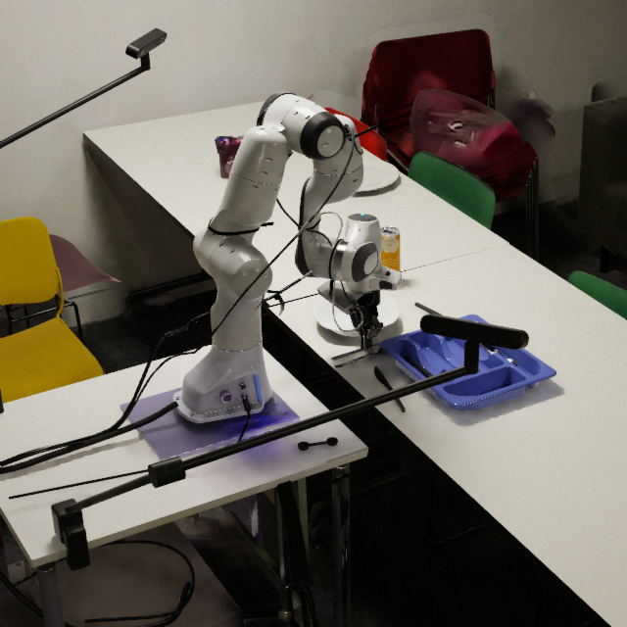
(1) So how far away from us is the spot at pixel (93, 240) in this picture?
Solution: 513 cm
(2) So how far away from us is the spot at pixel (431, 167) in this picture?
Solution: 456 cm
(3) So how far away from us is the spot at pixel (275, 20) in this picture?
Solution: 511 cm
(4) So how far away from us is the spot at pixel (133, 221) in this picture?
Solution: 517 cm
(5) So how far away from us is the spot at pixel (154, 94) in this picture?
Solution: 501 cm
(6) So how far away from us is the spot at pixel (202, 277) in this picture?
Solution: 524 cm
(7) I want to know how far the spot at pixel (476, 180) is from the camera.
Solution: 438 cm
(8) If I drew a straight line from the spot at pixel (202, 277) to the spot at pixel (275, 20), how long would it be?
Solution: 96 cm
